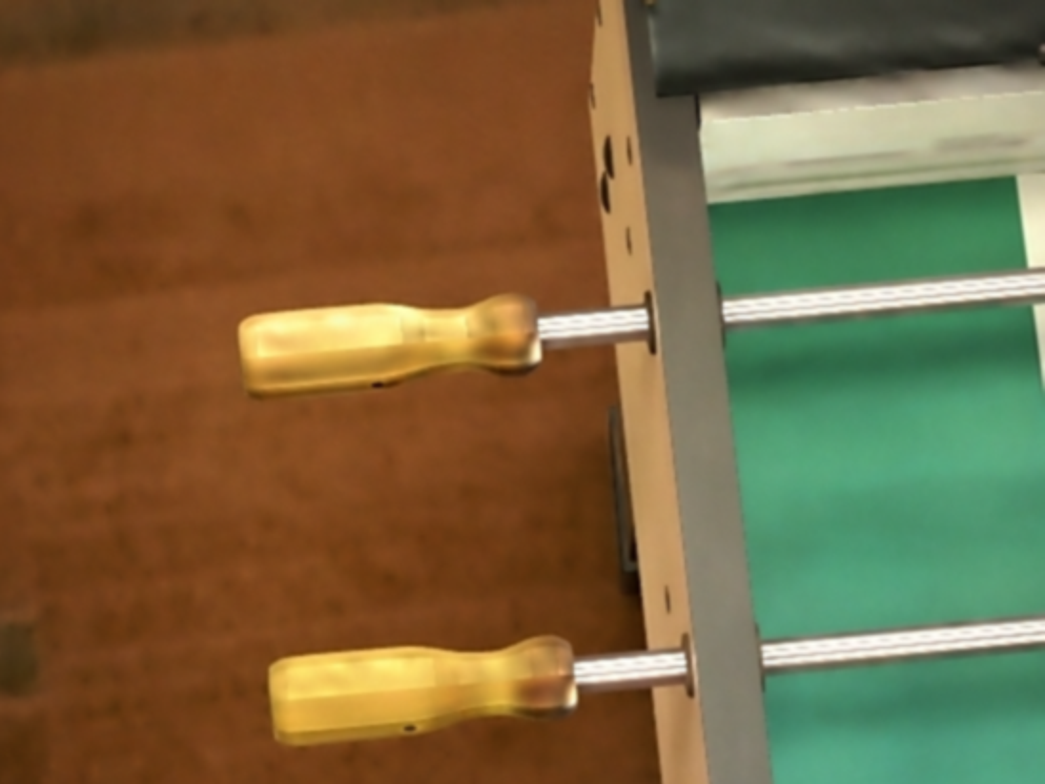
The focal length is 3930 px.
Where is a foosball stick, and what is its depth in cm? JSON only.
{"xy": [513, 342], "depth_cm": 165.4}
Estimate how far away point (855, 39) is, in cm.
165.9
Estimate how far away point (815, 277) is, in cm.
175.4
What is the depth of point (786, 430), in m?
1.738
